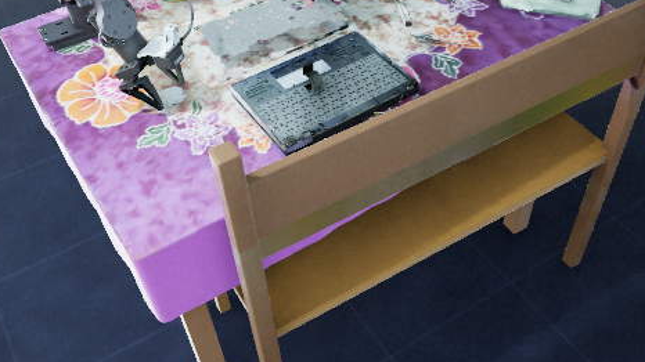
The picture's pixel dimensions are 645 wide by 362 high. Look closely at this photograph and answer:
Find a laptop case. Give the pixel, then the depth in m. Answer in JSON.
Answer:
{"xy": [298, 97], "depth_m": 1.297}

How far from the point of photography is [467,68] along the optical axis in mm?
1360

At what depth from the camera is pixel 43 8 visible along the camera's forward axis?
9.573ft

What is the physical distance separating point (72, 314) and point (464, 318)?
1057mm

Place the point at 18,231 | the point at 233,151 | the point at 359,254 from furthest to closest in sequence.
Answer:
the point at 18,231 → the point at 359,254 → the point at 233,151

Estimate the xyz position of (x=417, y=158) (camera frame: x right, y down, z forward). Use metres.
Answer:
(0.163, -0.039, 1.188)

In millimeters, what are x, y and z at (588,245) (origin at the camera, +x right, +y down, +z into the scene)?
(759, 183, 1959)

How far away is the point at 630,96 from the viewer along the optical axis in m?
1.45

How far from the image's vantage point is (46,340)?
6.054ft

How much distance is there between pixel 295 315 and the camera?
1.34 m

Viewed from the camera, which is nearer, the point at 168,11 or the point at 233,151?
the point at 233,151

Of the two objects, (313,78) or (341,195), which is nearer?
(341,195)

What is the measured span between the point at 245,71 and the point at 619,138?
0.84 metres

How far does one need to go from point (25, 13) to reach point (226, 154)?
2.34 metres

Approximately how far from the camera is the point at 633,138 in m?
2.23

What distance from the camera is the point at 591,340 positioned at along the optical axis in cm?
175.9

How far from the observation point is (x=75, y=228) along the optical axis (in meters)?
2.10

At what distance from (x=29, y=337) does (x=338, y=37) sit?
115.6cm
